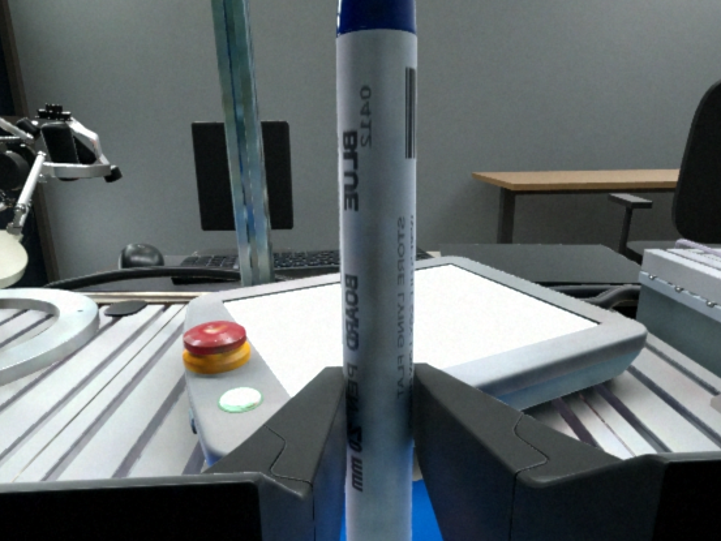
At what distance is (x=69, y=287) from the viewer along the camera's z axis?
1.957 feet

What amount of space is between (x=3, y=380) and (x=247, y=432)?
261 millimetres

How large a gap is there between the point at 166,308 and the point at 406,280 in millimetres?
542

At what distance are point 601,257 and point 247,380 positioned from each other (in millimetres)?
564

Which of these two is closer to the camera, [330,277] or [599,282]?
[330,277]

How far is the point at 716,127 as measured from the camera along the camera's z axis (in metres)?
1.580

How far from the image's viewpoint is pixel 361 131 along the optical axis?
8.4 centimetres

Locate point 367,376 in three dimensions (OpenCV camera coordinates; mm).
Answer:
(1, 20, 94)

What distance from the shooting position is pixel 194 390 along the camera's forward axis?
27.9 cm

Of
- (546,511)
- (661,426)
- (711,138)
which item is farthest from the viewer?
(711,138)

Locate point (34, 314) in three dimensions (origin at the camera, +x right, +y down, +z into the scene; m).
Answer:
(-0.363, 0.049, 0.536)

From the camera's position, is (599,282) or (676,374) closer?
(676,374)

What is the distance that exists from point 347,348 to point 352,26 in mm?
58

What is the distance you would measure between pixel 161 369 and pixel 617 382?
36.4 centimetres

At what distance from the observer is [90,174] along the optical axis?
2.052 feet

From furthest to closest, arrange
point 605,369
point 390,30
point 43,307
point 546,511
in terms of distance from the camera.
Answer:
point 43,307 → point 605,369 → point 390,30 → point 546,511

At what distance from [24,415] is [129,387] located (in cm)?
7.3

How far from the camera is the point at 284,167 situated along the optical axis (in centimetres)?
202.2

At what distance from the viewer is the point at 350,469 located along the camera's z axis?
0.102m

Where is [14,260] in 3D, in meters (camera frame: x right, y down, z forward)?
(-0.302, -0.009, 0.422)

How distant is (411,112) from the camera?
0.282 ft

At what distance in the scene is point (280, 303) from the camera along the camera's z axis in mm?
421

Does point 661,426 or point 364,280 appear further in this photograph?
point 661,426
